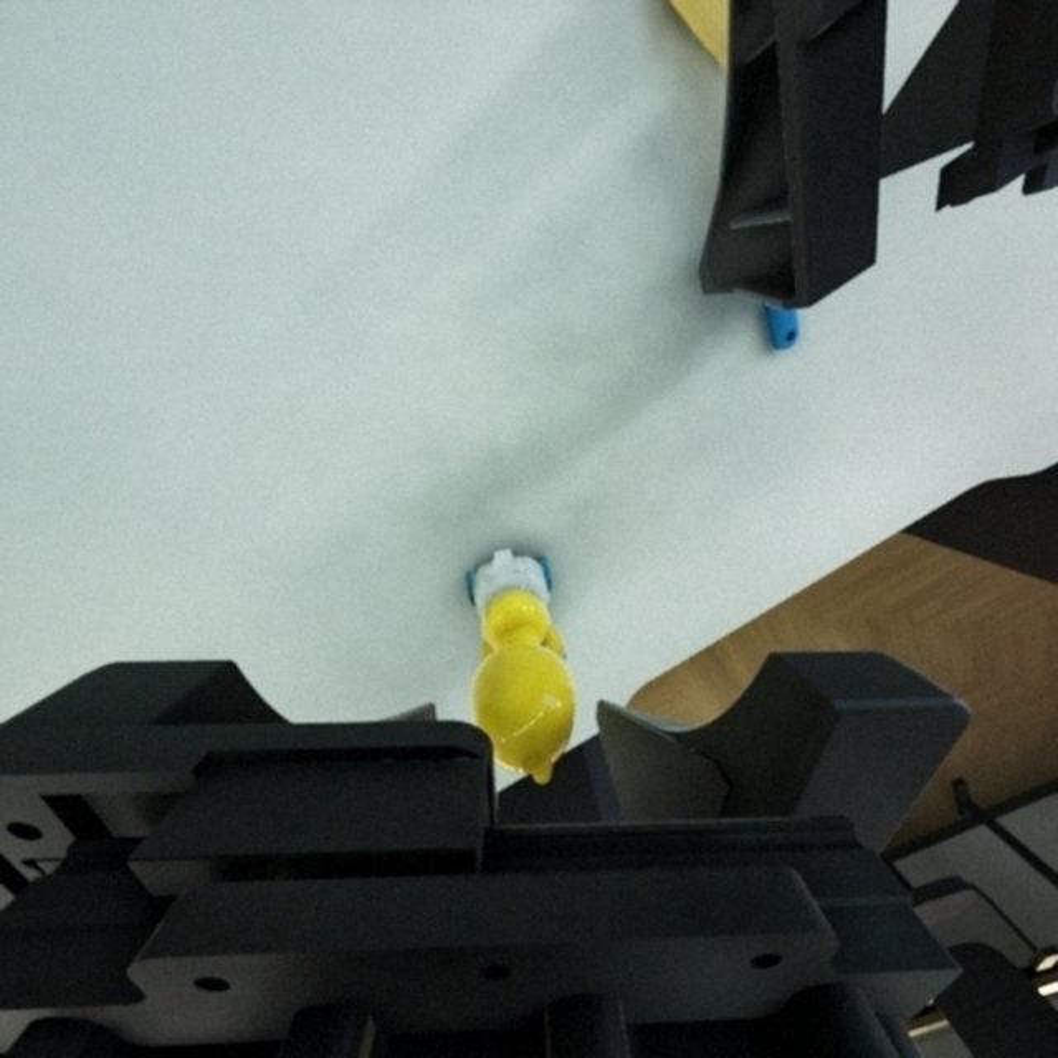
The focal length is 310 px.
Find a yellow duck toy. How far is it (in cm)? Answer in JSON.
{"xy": [534, 693], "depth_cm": 13.0}
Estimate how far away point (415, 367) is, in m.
0.17
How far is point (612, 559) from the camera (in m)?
0.23
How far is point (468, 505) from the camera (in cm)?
20.2
